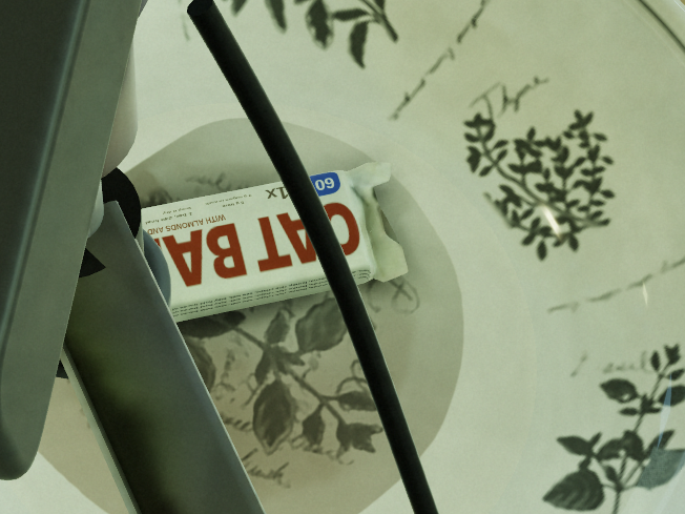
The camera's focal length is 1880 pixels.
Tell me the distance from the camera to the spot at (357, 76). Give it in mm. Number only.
640

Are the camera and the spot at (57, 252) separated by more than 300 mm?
Nope

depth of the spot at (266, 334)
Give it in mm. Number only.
606

